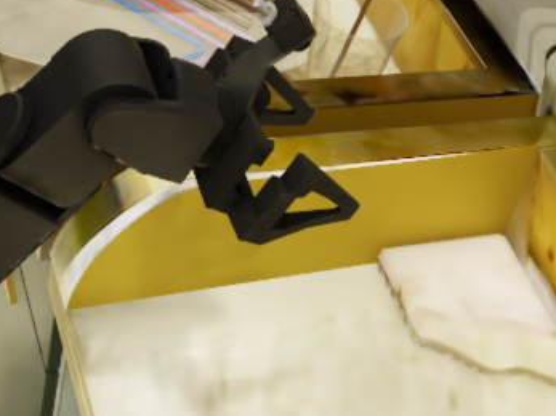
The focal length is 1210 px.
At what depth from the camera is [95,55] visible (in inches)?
29.29

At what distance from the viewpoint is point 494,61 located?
1.123 m

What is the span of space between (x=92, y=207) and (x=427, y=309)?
0.951 ft

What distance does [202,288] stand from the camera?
1.008 m

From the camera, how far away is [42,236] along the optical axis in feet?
2.598

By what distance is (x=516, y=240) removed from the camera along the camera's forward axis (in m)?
1.098

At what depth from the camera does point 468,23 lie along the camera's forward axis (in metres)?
1.161

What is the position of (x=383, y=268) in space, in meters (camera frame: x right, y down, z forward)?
(0.092, 0.053, 1.057)

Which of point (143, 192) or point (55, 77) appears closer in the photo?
point (55, 77)

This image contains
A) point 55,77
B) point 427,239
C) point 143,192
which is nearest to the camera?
point 55,77

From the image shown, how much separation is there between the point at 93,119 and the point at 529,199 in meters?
0.483

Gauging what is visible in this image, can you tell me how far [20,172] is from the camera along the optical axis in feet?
2.468

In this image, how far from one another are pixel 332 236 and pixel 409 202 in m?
0.073

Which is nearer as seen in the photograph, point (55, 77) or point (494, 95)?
point (55, 77)

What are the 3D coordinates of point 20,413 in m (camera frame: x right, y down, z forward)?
(-0.279, 0.222, 1.343)

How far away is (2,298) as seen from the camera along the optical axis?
54.87 inches

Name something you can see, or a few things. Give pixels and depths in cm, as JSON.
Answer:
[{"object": "pink cloth", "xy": [457, 287], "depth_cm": 104.0}]

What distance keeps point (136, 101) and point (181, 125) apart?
1.32 inches
